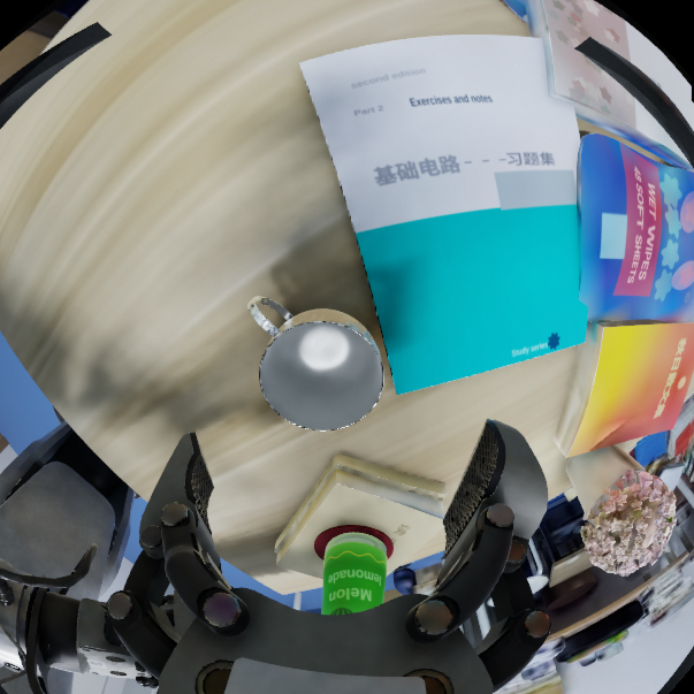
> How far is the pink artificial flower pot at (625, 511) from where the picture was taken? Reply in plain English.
In this image, the depth of the pink artificial flower pot at (625, 511) is roughly 20 centimeters.
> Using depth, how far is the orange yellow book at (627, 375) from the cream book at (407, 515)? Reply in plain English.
The distance separating the orange yellow book at (627, 375) and the cream book at (407, 515) is roughly 27 centimeters.
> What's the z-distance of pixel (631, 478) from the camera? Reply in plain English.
In camera coordinates, pixel (631, 478) has a depth of 22 centimeters.
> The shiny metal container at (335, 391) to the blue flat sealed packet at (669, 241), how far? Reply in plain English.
Measured point to point, the shiny metal container at (335, 391) and the blue flat sealed packet at (669, 241) are 35 centimeters apart.
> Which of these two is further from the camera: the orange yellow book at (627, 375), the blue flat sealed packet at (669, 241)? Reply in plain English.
Of the orange yellow book at (627, 375) and the blue flat sealed packet at (669, 241), the more distant from the viewpoint is the orange yellow book.
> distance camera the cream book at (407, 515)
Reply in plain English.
From the lens, the cream book at (407, 515) is about 28 centimeters away.
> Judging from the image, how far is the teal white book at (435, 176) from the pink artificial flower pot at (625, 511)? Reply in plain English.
The actual distance between the teal white book at (435, 176) and the pink artificial flower pot at (625, 511) is close to 35 centimeters.
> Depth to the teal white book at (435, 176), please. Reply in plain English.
From where the picture was taken, the teal white book at (435, 176) is about 19 centimeters away.
